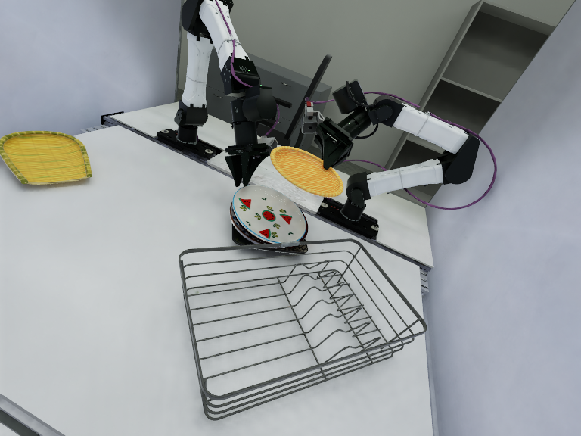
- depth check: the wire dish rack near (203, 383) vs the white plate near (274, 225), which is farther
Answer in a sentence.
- The white plate is the farther one.
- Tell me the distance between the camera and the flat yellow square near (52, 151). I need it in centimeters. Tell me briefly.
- Close to 75.5 cm.
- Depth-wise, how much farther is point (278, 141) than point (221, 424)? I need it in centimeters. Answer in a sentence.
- My estimate is 174.2 cm.
